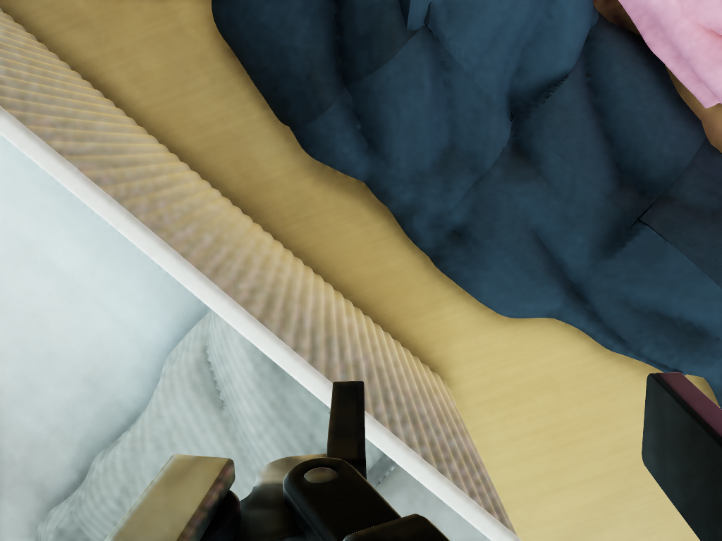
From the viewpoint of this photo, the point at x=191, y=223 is 24.4 centimeters away.
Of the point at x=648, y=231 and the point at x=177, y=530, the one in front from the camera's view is the point at x=177, y=530.
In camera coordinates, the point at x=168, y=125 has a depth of 33.5 centimeters.
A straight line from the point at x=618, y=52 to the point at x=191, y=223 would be 19.1 centimeters long.
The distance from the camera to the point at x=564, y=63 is 30.2 centimeters.
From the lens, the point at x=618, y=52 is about 30.7 centimeters away.
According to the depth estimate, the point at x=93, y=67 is 33.0 centimeters from the camera.
